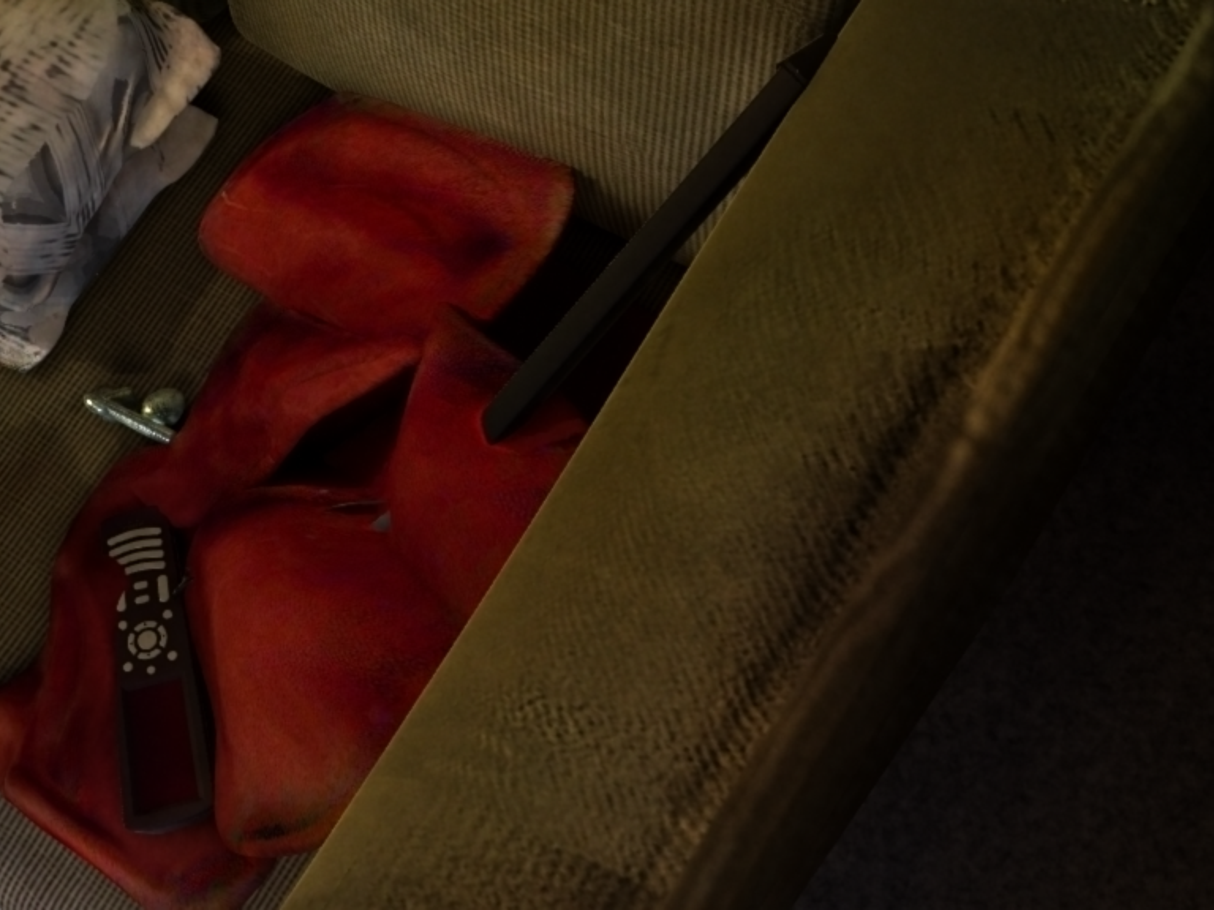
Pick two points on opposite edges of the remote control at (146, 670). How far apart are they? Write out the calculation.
Actual size ≈ 5.3 cm
Opposite edges: (117, 673), (195, 666)
Size in the image = √((195 - 117)² + (673 - 666)²) = 78 px
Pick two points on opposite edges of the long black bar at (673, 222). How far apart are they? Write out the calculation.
Actual size ≈ 31.3 cm
Opposite edges: (487, 442), (833, 33)
Size in the image = √((833 - 487)² + (442 - 33)²) = 536 px
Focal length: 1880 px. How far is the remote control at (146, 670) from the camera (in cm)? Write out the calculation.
Distance from the camera = focal length · actual size / size in the image = 1880 · 5.3 / 78 = 127.7 cm
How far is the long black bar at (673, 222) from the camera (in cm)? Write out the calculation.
Distance from the camera = focal length · actual size / size in the image = 1880 · 31.3 / 536 = 109.8 cm
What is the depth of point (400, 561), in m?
1.15
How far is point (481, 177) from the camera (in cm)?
126.5
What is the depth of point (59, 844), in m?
1.27
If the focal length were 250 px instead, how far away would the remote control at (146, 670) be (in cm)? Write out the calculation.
Distance from the camera = focal length · actual size / size in the image = 250 · 5.3 / 78 = 17.0 cm
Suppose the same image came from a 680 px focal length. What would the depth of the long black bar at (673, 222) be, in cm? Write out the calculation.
Distance from the camera = focal length · actual size / size in the image = 680 · 31.3 / 536 = 39.7 cm
